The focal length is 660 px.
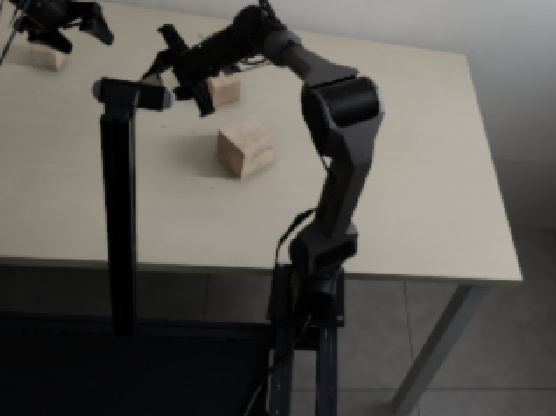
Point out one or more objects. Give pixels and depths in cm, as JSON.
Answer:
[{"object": "wooden cube", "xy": [243, 158], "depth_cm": 129.4}]

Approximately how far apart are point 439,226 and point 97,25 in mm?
745

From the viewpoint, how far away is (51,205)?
4.173 feet

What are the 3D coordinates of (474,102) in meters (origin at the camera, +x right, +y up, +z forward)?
(0.493, 0.262, 1.579)

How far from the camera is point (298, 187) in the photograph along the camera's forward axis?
4.439 feet

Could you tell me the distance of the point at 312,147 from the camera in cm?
142.2

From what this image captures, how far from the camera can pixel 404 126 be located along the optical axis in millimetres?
1495

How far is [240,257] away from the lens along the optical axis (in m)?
1.24

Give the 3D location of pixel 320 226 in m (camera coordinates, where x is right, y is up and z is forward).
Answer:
(0.069, -0.025, 1.020)

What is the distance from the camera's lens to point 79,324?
3.840ft

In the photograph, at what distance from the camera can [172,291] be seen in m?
2.05

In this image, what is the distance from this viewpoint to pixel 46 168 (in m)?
1.32
